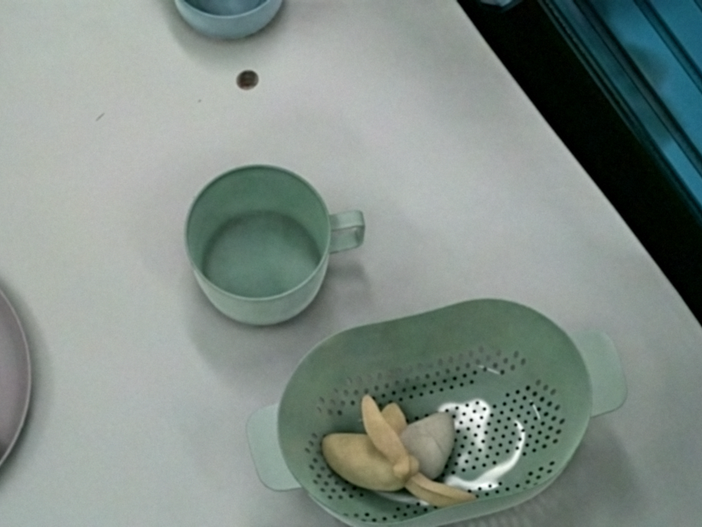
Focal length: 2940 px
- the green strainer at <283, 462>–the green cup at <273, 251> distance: 0.8 feet
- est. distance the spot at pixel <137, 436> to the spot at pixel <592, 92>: 1.8 feet
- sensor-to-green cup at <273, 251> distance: 8.4 feet
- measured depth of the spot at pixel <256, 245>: 8.4 feet
